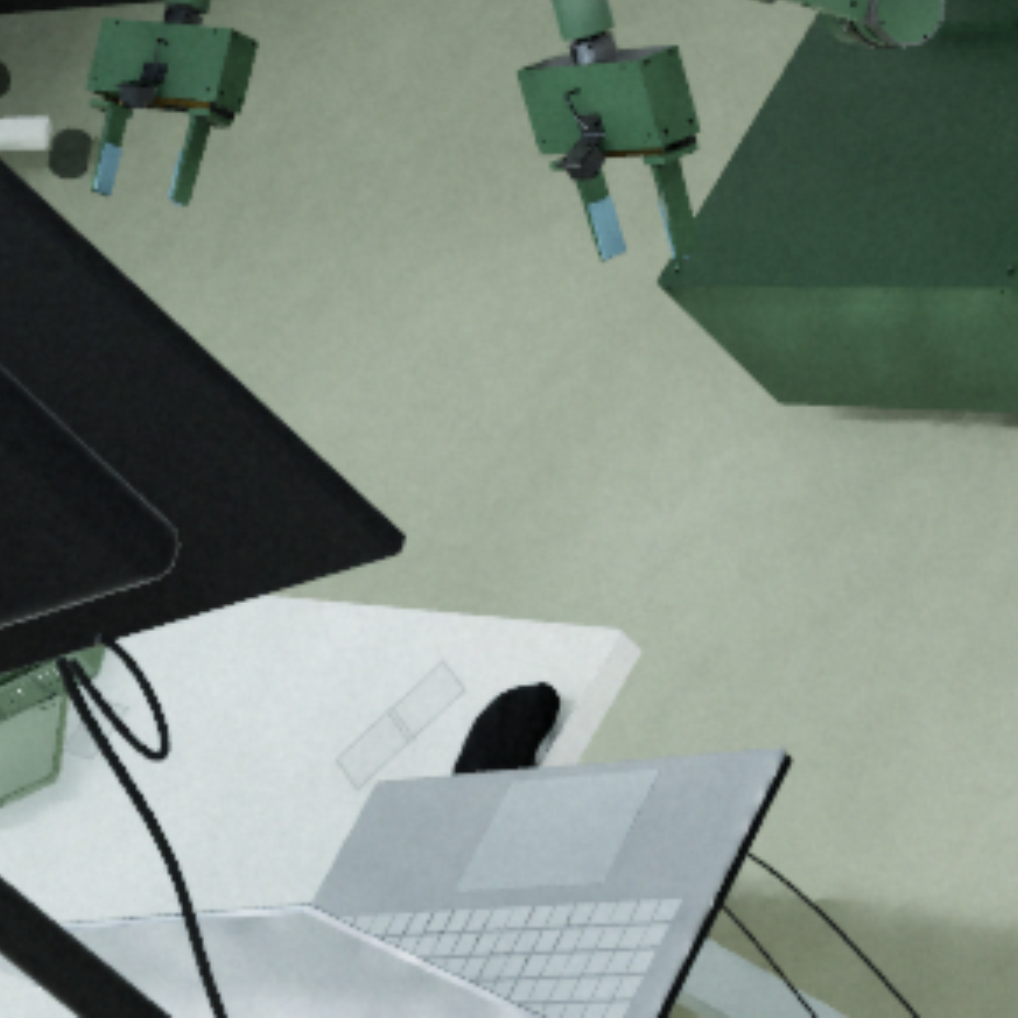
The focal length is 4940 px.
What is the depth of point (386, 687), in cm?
360.6
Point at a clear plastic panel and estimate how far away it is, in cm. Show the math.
Position in the image: (362, 750)
Edges: (346, 775), (454, 675)
Apparent size = √((454 - 346)² + (775 - 675)²) = 147 px
True size ≈ 10.6 cm
Depth = focal length × true size / apparent size = 4940 × 10.6 / 147 = 356.2 cm
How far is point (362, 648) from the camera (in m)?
3.663
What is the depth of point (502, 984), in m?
3.075
